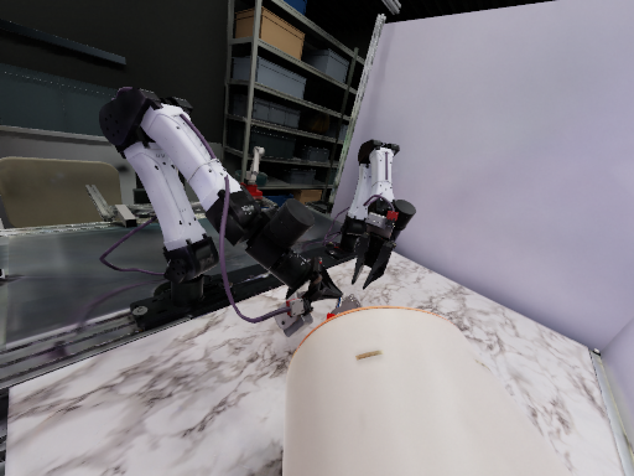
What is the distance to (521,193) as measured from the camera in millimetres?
819

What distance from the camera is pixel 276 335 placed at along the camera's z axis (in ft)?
1.702

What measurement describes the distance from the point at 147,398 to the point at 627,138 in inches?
49.60

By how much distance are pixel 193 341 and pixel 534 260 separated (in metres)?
1.048

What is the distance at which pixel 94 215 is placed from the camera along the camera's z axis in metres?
1.185

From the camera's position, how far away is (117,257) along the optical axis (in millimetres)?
645

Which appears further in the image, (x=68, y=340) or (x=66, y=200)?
(x=66, y=200)

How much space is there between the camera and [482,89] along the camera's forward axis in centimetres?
86.1

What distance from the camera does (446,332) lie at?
245 millimetres

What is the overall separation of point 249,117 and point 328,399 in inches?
83.24

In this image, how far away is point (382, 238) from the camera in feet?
1.880

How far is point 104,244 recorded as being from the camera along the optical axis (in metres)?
0.684

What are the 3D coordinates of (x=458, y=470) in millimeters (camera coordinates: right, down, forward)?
(81, 133, 137)

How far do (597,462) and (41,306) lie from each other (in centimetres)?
104.4

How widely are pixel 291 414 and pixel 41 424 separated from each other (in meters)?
0.347

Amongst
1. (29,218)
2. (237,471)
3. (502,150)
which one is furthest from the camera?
(29,218)

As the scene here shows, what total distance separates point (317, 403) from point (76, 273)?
0.671m

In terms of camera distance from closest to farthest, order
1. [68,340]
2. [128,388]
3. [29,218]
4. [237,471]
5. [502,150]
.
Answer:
[237,471] → [128,388] → [68,340] → [502,150] → [29,218]

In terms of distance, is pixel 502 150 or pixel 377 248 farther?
pixel 502 150

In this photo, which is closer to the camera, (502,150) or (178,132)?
(178,132)

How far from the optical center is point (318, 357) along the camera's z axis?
0.233 meters

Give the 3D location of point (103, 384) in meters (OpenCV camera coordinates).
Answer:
(-0.324, 0.223, 0.363)

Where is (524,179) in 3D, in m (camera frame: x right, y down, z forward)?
(0.703, -0.199, 0.811)
